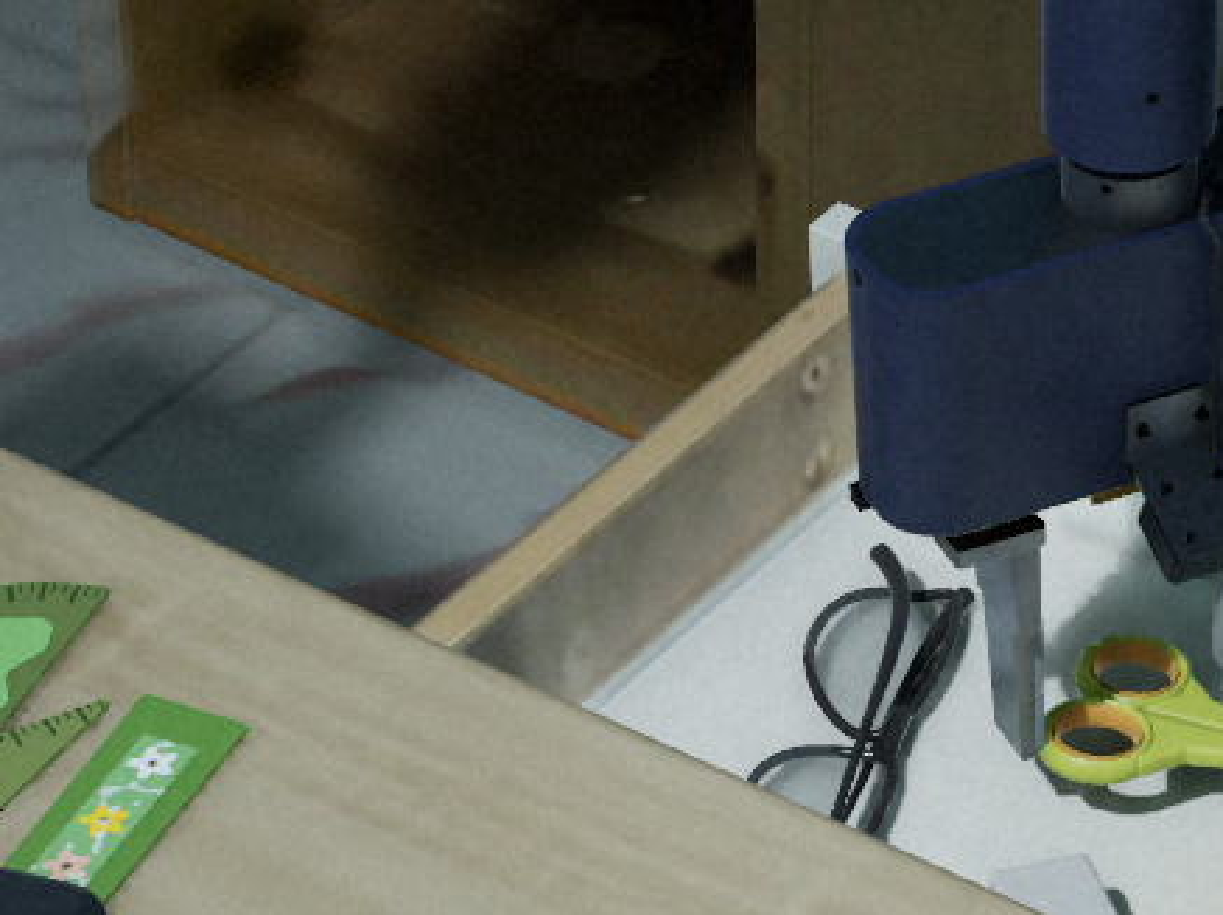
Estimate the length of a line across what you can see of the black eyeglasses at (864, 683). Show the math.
Physical span ≈ 3.8 cm
Edge pixels: (803, 657), (919, 707)
Span in pixels = √((919 − 803)² + (707 − 657)²) = 126 px
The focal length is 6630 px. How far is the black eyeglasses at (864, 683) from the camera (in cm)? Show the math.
Depth = focal length × physical span / span in pixels = 6630 × 3.8 / 126 = 200.0 cm
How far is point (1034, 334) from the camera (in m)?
1.775
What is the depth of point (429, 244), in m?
3.178
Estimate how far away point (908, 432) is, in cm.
178.5
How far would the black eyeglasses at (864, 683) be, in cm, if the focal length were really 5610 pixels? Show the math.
Depth = focal length × physical span / span in pixels = 5610 × 3.8 / 126 = 169.2 cm
